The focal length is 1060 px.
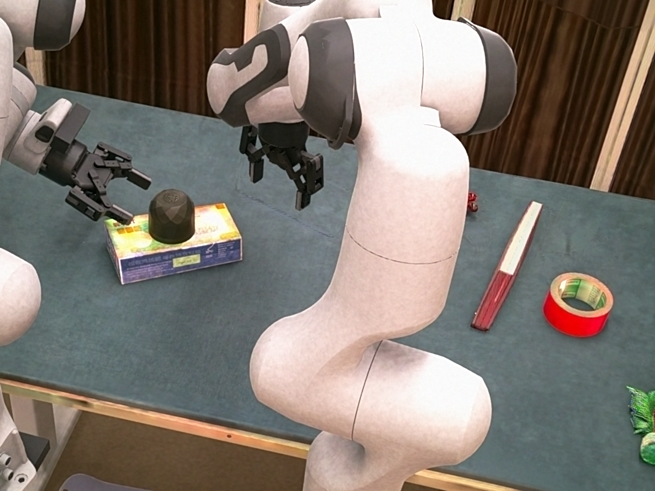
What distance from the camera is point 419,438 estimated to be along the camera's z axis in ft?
3.453

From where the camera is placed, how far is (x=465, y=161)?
3.134 ft

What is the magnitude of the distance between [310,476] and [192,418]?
373 mm

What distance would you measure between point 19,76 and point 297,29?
558 millimetres

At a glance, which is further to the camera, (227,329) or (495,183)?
(495,183)

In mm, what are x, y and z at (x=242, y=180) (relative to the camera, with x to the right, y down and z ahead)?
(-153, -117, 1906)

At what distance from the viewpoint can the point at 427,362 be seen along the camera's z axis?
107.4 cm

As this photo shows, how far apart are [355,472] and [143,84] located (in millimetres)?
1410

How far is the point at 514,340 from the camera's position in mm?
1667

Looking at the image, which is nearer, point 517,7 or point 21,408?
point 21,408

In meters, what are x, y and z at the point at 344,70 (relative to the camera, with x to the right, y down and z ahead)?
(0.015, -0.155, 0.946)

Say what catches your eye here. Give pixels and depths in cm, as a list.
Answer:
- red tape roll (585, 289): 173.6 cm
- black faceted container (179, 229): 167.1 cm

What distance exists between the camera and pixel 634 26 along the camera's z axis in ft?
6.602

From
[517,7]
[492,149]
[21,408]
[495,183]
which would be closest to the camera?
[495,183]

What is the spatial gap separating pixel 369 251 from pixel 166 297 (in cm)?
75.9

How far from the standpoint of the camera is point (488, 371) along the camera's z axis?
63.56 inches

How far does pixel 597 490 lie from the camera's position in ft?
4.811

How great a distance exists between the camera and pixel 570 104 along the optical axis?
2235 mm
